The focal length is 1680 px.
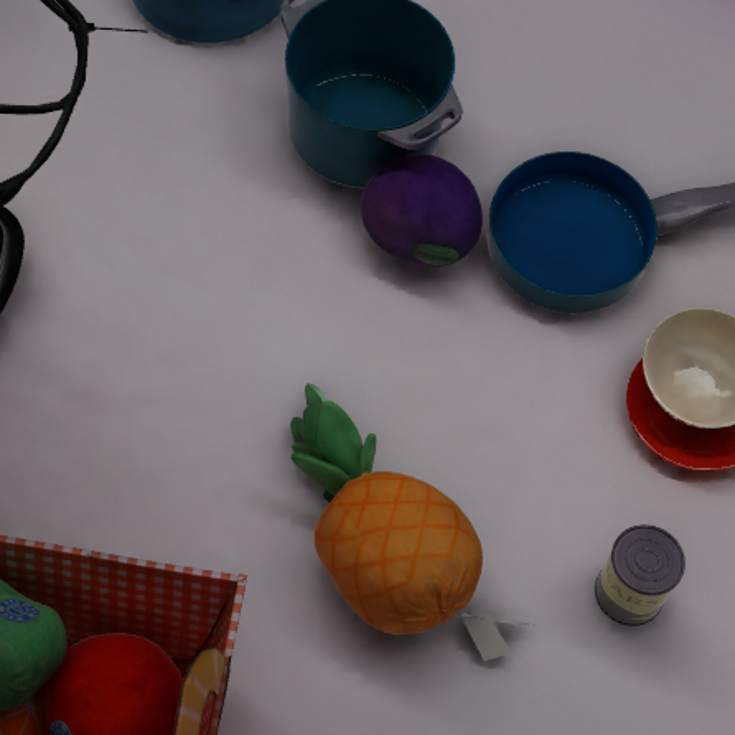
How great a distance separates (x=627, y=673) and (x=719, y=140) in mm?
399

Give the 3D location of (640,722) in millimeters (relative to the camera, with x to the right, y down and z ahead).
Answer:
(163, 212, 1004)

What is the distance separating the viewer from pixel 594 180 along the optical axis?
3.827 ft

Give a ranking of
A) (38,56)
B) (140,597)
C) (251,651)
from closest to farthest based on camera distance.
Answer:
(140,597)
(251,651)
(38,56)

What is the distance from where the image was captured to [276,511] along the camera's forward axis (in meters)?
1.052

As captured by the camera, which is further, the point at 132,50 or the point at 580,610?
the point at 132,50

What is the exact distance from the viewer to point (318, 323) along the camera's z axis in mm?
1112

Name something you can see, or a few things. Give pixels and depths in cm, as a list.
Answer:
- small blue frying pan (569,205): 116.0 cm
- purple plush toy (430,224): 108.9 cm
- teal pot (397,66): 119.4 cm
- red plush toy (98,686): 91.2 cm
- small tin can (636,567): 98.1 cm
- orange pineapple toy (373,552): 96.1 cm

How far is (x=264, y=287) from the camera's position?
1.123 meters

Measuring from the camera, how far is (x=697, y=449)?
1.080 metres

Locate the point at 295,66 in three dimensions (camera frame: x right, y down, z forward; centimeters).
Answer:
(-4.9, -20.7, 115.2)

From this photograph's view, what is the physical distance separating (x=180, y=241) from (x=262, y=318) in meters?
0.082

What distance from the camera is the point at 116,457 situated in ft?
3.489

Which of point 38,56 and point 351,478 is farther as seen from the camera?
point 38,56

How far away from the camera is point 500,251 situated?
1.109 m

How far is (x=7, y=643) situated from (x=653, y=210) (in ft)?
1.697

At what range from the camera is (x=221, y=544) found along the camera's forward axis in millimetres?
1041

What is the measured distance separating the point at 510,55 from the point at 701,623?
0.438m
